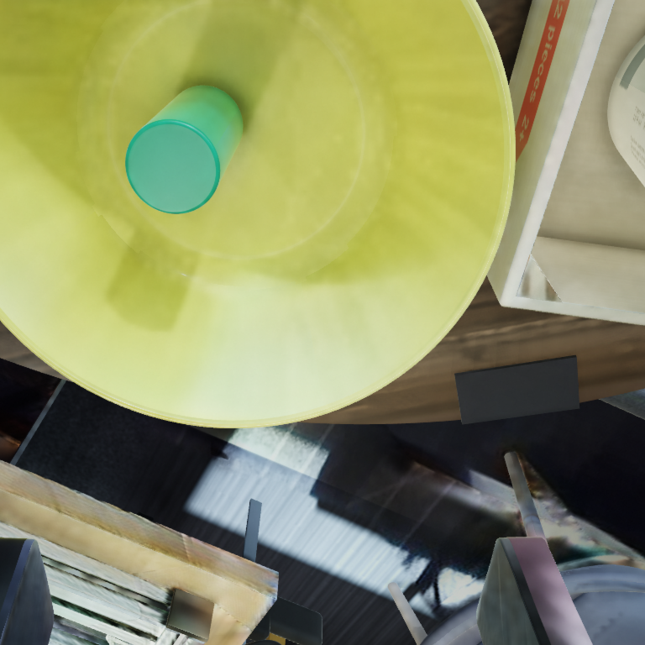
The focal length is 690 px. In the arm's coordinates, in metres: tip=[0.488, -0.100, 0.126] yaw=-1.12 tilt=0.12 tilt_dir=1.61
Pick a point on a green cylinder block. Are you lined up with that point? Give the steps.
Green cylinder block: at (194, 164)
Going straight down, the gripper lands at: (305, 206)
Gap right in the picture ≈ -0.032 m
Gap up in the picture ≈ 0.033 m
Picture right, in the arm's axes = (cos(yaw), sin(yaw)) = (cos(-1.12), sin(-1.12)) = (0.436, -0.900)
Picture up, in the arm's axes = (-sin(yaw), cos(yaw)) = (0.900, 0.436)
Move = gap right × picture right + gap up × picture up = -0.032 × (0.436, -0.900) + 0.033 × (0.900, 0.436) = (0.016, 0.043) m
New position = tip + move = (0.488, -0.100) + (0.016, 0.043) = (0.504, -0.057) m
Length of the move = √(0.016² + 0.043²) = 0.046 m
Lined up (within 0.02 m)? 0.046 ≥ 0.02, so no
